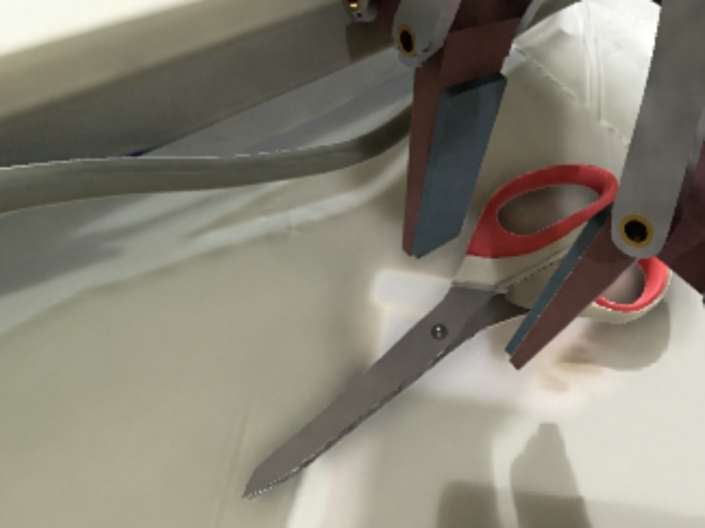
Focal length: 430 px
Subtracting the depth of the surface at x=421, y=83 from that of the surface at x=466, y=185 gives 1 inch.
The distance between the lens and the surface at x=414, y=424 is 5 inches.
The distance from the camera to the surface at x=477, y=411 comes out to 5 inches.
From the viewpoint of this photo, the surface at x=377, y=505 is 5 inches away.
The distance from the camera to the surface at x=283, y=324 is 6 inches.
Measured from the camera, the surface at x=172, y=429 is 5 inches away.
